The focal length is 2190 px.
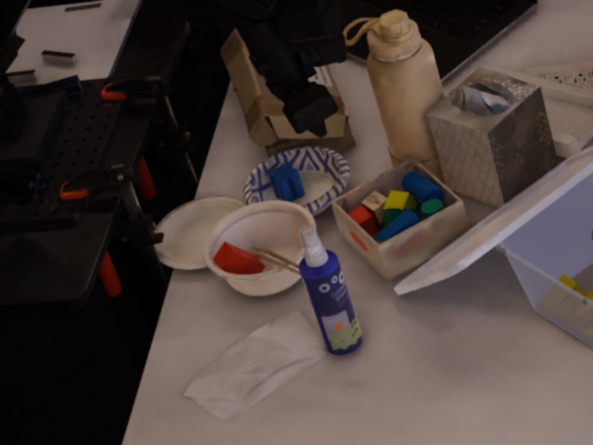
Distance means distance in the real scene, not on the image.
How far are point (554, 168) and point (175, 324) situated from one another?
0.547 meters

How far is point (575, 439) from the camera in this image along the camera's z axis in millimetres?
2559

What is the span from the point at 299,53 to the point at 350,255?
1.033ft

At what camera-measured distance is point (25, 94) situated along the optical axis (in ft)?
10.149

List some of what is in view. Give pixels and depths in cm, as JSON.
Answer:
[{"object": "blue spray bottle", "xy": [333, 295], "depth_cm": 271.1}, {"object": "thin white sheet", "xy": [291, 352], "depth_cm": 279.8}, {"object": "grey box", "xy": [489, 108], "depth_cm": 296.2}]

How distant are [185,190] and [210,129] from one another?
19.7 centimetres

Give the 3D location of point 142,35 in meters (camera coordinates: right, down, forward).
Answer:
(-0.224, -0.272, 3.193)

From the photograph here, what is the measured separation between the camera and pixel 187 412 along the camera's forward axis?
276.7cm

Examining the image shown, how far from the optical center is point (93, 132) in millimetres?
3016

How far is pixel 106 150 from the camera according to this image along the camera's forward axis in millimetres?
2984

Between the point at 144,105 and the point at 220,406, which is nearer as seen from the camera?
the point at 220,406

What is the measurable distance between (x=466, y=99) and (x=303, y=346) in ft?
1.285

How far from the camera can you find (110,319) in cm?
415.8

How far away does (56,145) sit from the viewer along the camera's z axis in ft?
9.891

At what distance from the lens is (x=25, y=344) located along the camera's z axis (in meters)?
4.165

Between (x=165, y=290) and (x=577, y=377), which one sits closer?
(x=577, y=377)

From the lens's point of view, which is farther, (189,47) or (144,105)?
(189,47)

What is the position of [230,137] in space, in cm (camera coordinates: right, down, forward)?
(-9.7, -12.4, 320.0)
